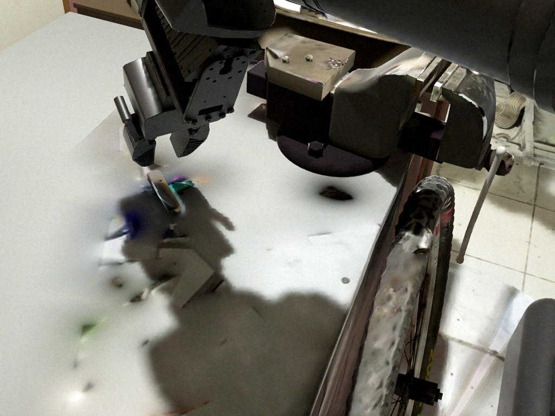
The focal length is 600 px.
- Tell me how far into the scene the spot at x=205, y=93 sits, measured from the camera.
- about 431 millimeters
- Tell me how far into the scene the spot at x=292, y=149 sits, measured from the camera.
- about 725 millimeters
- Tell me how far into the scene the spot at x=512, y=405 sits, measured from the camera.
- about 1077 millimeters
- Tell me how far into the scene the spot at x=189, y=28 sits, measured from the camera.
- about 351 millimeters
- Tell me how far into the scene the spot at x=141, y=90 sits, measured from the camera.
- about 492 millimeters
- Tell me how far into the scene the spot at x=381, y=333 sits, measured from the camera.
- about 660 millimeters
